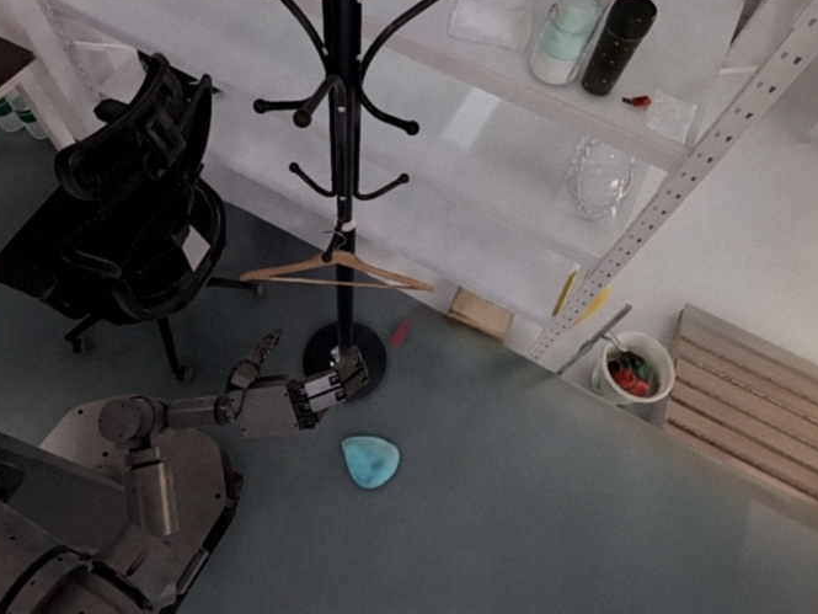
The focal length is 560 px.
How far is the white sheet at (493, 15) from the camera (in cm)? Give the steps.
Actual size ≈ 17.4 cm
Edge pixels: (456, 7), (531, 23)
Apparent size = √((531 - 456)² + (23 - 7)²) = 77 px
Distance from the camera = focal length × actual size / apparent size = 560 × 17.4 / 77 = 126.5 cm
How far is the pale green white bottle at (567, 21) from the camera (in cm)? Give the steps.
Actual size ≈ 10.0 cm
Edge pixels: (548, 12), (593, 34)
Apparent size = √((593 - 548)² + (34 - 12)²) = 50 px
Distance from the camera = focal length × actual size / apparent size = 560 × 10.0 / 50 = 112.0 cm
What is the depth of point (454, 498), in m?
1.878
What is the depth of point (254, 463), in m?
1.883
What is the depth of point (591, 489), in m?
1.928
